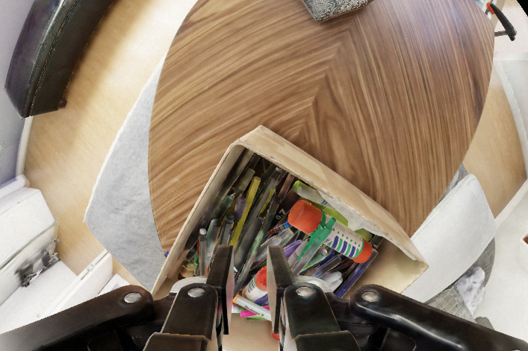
Going by the picture from the wrist, should the gripper shift up or shift down to point at the dark pen at (225, 185)? up
Going by the picture from the wrist, should the gripper shift up or shift down to point at pixel (238, 331)? down
Going by the picture from the wrist, should the gripper shift up or shift down to point at pixel (219, 71)? up
How much more must the gripper move forward for its fingers to be level with the pen at (322, 236)? (Unit: inches) Digits only. 2.9
Looking at the image, does pixel (238, 331) sit to the right of the end effector? Return a boolean. False
How far is pixel (414, 223) from my fingertips? (Unit: inches) Digits only. 10.4
How big is the sideways gap from the hand to the pen at (322, 236), and which way? (Unit: inches) right by 2.4
